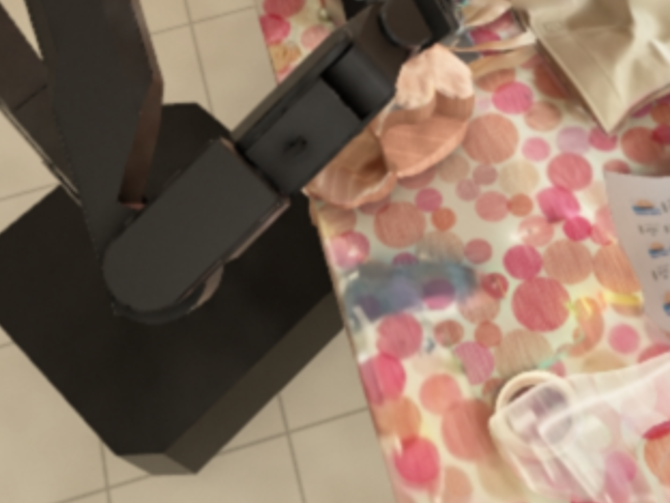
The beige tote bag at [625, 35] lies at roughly 1.10 m from the camera.
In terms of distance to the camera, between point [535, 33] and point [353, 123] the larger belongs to point [535, 33].
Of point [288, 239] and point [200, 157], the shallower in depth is point [200, 157].
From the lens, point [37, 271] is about 1.70 m away.
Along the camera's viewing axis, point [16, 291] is 1.69 m out.
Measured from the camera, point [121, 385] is 1.57 m away.
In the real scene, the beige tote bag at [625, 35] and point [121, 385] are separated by 1.08 m, point to point.
